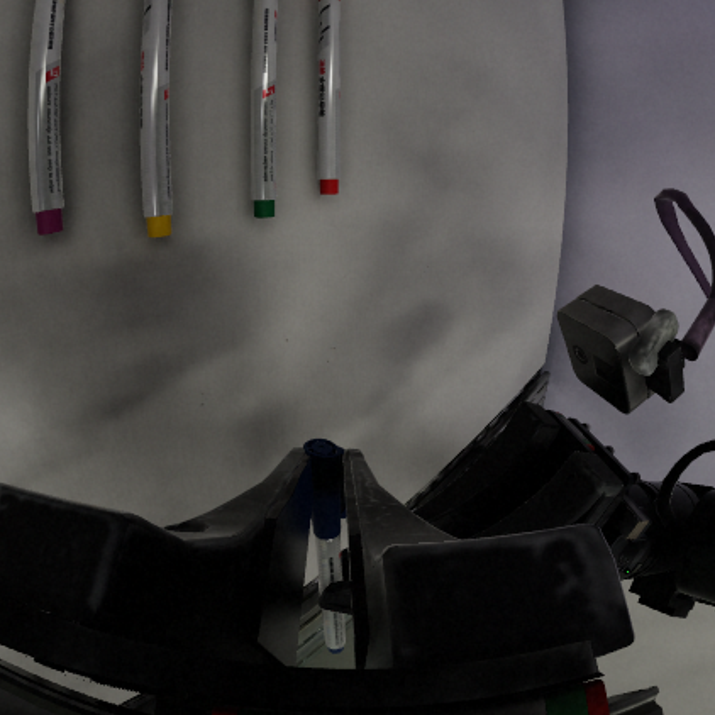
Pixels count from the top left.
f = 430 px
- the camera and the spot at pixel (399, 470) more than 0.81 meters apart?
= no
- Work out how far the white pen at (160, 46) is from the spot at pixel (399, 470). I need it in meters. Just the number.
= 0.325
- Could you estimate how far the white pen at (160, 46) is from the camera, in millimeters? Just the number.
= 107
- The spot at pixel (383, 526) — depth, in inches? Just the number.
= 3.1
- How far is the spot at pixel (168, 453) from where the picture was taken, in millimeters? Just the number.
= 173
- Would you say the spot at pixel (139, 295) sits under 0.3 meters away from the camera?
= yes
